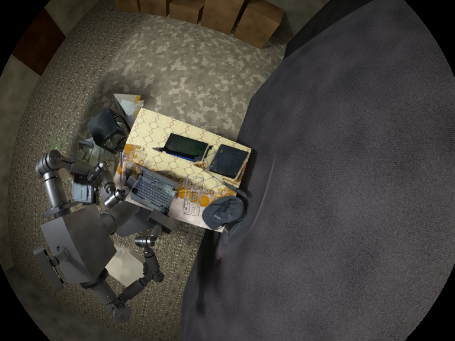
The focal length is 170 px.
> In the real world, how long is the dark grey cap at pixel [226, 208]? Roughly is fine. Tell me briefly.
Around 29cm long.
> What depth would a depth sensor at the camera report for the dark grey cap at pixel [226, 208]? Roughly is fine. Tell me briefly.
I'd estimate 110cm.
